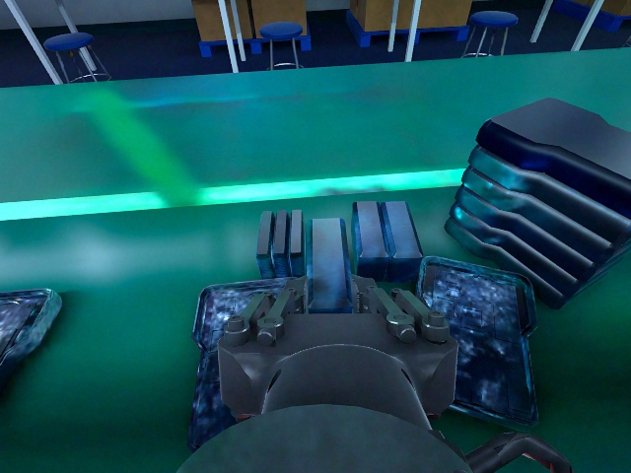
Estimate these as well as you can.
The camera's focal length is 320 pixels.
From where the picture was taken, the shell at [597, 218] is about 25 centimeters away.
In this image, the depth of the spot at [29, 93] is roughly 75 centimeters.
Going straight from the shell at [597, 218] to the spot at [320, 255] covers 22 centimeters.
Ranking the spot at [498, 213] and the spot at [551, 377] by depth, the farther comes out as the spot at [498, 213].
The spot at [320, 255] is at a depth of 23 centimeters.
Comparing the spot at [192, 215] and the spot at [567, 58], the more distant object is the spot at [567, 58].
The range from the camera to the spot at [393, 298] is 17 centimeters.
